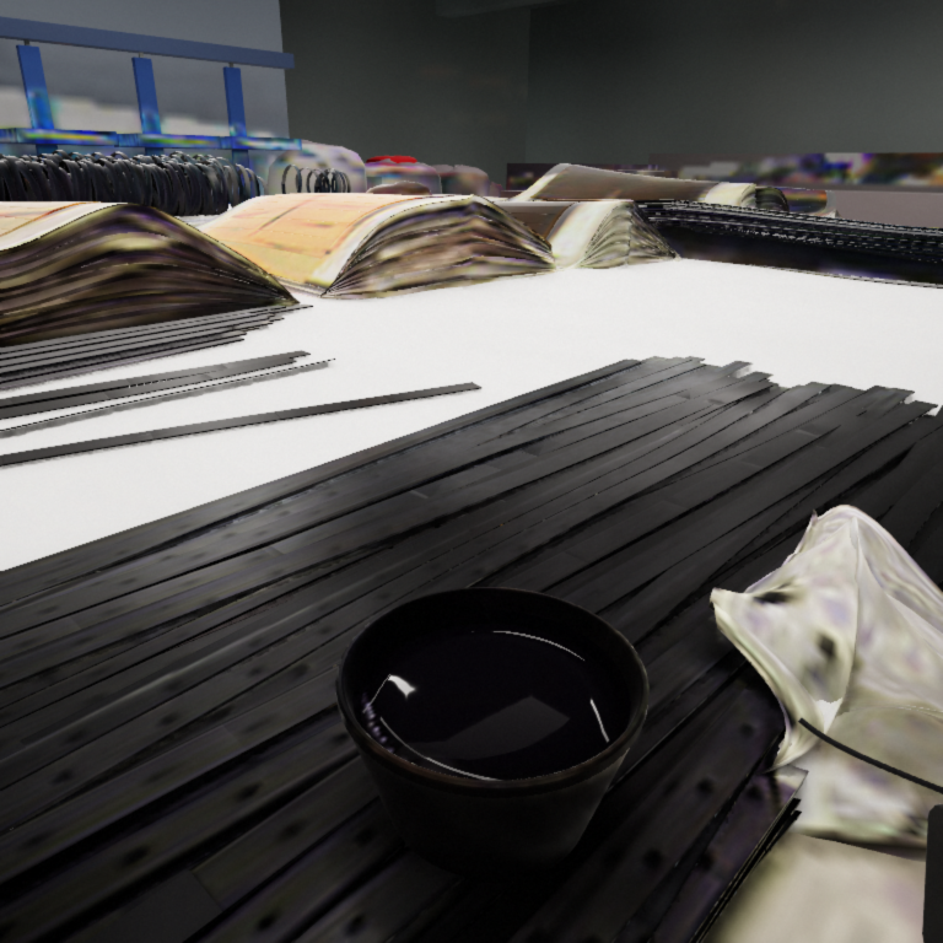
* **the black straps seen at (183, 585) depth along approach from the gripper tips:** 0.188 metres
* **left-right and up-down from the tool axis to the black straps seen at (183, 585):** Left by 0.096 metres / down by 0.017 metres
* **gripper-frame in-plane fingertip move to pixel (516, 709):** Right by 0.013 metres / down by 0.020 metres
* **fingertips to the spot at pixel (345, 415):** Left by 0.074 metres / up by 0.041 metres / forward by 0.394 metres
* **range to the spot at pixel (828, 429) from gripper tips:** 0.417 metres
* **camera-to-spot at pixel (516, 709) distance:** 0.155 metres
